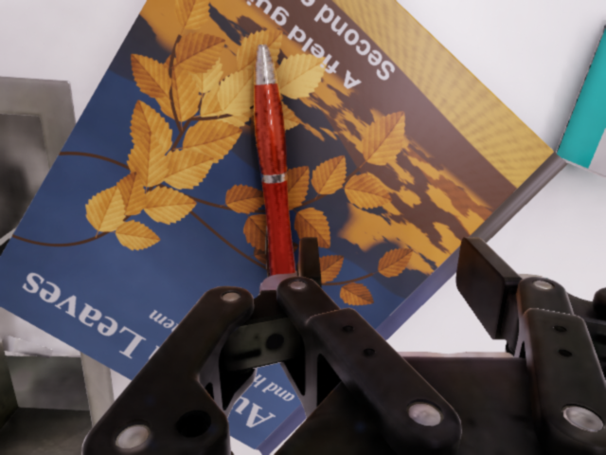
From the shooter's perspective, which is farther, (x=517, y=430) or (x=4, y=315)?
(x=4, y=315)

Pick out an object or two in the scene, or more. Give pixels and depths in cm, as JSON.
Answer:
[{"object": "red pen", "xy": [264, 112], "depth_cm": 17.7}]

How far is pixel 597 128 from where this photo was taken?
0.208 metres

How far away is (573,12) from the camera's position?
212 millimetres

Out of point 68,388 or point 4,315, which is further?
point 68,388

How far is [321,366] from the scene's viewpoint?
0.097 meters

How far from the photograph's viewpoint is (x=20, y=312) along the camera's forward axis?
22.6cm

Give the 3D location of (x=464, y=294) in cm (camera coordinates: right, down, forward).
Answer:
(6.1, 2.5, 16.0)

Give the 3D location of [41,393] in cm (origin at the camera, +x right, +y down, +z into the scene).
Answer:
(-33.4, 21.2, 54.1)

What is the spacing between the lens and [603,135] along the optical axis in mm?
203

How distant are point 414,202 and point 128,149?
0.137 meters

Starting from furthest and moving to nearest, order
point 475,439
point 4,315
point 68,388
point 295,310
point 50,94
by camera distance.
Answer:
1. point 68,388
2. point 4,315
3. point 50,94
4. point 295,310
5. point 475,439

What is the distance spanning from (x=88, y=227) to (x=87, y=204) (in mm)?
12

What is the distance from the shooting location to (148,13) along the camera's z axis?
0.174 m

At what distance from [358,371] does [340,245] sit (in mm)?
135

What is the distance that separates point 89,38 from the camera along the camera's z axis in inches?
8.58

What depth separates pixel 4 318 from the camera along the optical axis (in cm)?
46.0

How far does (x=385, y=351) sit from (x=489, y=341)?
237 millimetres
